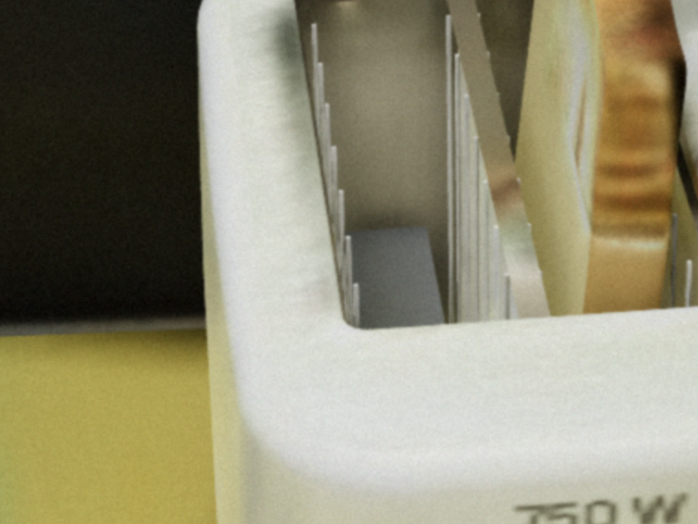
Given the spot at pixel [190, 309] and the spot at pixel [305, 291], return the one closer to the camera. spot at pixel [305, 291]
Check which of the spot at pixel [351, 208] and the spot at pixel [651, 499] is farther from the camera. spot at pixel [351, 208]
How much distance separates the camera from the spot at pixel [126, 490], in centimeters? Leave out the unit. 95
Estimate depth: the spot at pixel [382, 423]. Answer in centimeters. Leave out the unit. 70
